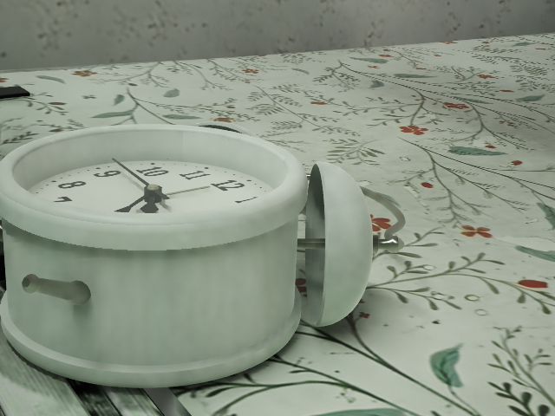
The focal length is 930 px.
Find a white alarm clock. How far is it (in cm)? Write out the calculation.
Position in the image: (196, 211)
Opposite edges: (4, 254), (372, 254)
Apparent size = 372 - 4 = 368 px
Physical size ≈ 11.5 cm
Distance from the camera = focal length × physical size / apparent size = 930 × 11.5 / 368 = 29.1 cm
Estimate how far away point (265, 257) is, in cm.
28.5
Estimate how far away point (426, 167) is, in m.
0.50
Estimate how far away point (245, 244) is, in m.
0.28
